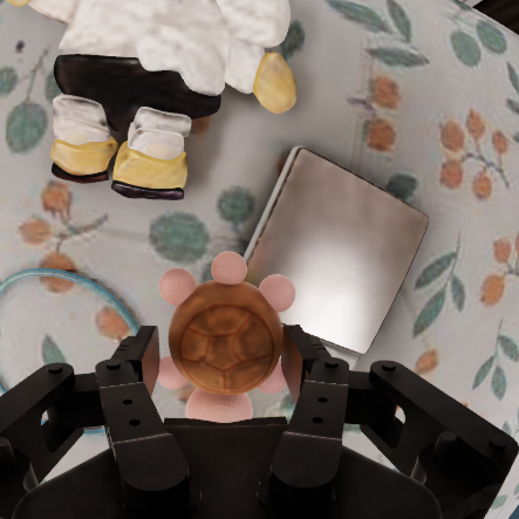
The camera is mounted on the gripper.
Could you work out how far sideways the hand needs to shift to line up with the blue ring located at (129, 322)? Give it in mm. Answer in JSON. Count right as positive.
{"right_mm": -56}

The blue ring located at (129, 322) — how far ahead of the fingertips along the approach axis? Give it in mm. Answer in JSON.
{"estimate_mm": 66}

